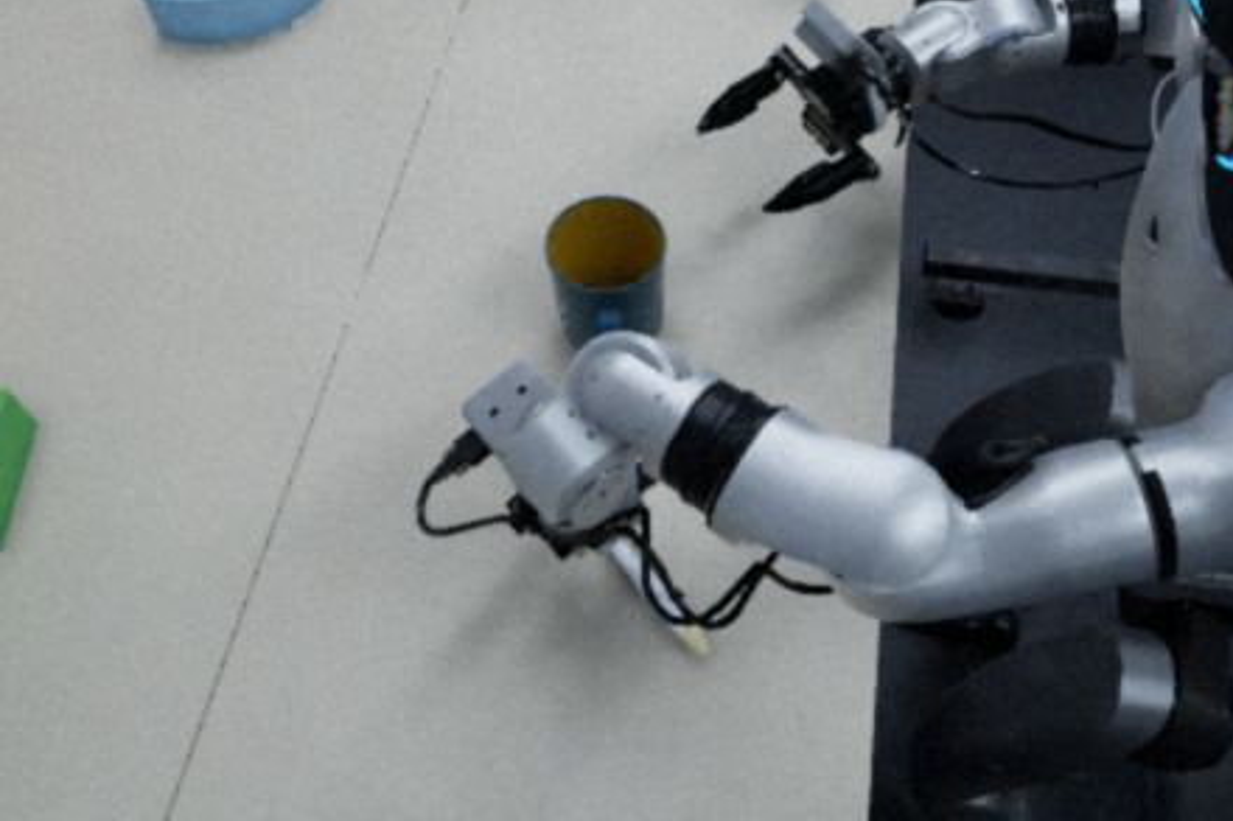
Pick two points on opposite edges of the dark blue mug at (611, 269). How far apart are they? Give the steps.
Actual size ≈ 7.6 cm
Opposite edges: (552, 278), (666, 261)
Size in the image = √((666 − 552)² + (278 − 261)²) = 115 px
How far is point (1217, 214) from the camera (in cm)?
61.3
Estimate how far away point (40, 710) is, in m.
0.734
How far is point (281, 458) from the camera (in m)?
0.832
